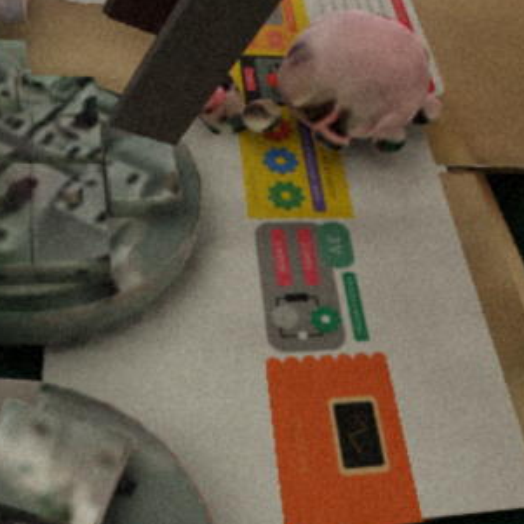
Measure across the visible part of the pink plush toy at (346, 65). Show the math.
Physical span ≈ 6.1 cm
Endpoints: (311, 22), (405, 135)
Span in pixels = √((405 − 311)² + (135 − 22)²) = 147 px
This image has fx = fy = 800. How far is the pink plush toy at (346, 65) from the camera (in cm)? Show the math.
Distance = focal length × physical span / span in pixels = 800 × 6.1 / 147 = 33.2 cm
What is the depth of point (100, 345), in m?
0.251
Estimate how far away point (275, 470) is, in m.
0.236
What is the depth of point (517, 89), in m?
0.384
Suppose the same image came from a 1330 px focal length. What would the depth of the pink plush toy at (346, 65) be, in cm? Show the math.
Distance = focal length × physical span / span in pixels = 1330 × 6.1 / 147 = 55.2 cm
